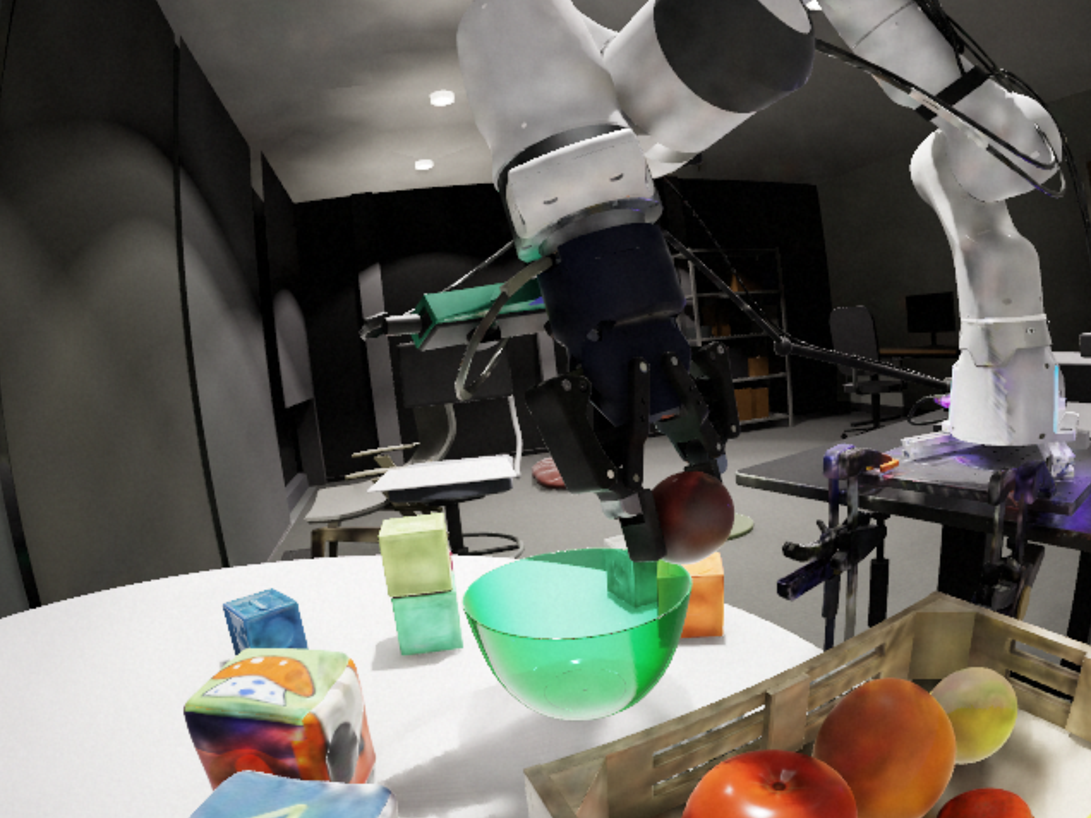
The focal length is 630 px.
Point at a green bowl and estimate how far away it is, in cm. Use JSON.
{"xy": [594, 611], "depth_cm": 46.6}
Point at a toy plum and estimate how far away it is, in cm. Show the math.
Pixel: (690, 510)
Edge pixels: (688, 471), (702, 560)
Size in the image = √((702 - 688)² + (560 - 471)²) = 90 px
Actual size ≈ 4.7 cm
Depth = focal length · actual size / size in the image = 630 · 4.7 / 90 = 32.9 cm
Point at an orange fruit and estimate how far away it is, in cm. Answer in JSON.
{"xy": [892, 748], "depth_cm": 20.5}
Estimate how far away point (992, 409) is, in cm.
55.1
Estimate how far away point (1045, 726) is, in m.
0.238
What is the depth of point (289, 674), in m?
0.312
